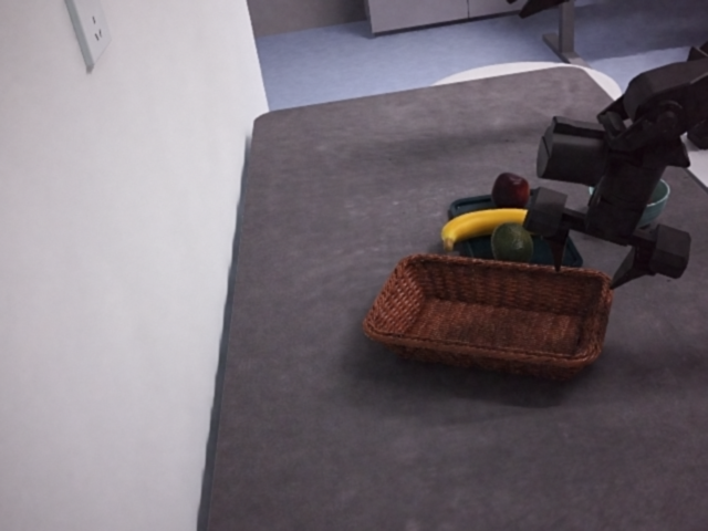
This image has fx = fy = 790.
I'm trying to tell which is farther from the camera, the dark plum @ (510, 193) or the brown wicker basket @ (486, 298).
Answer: the dark plum
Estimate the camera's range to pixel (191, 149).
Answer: ~1.20 m
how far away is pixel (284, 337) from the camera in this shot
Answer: ~1.13 m
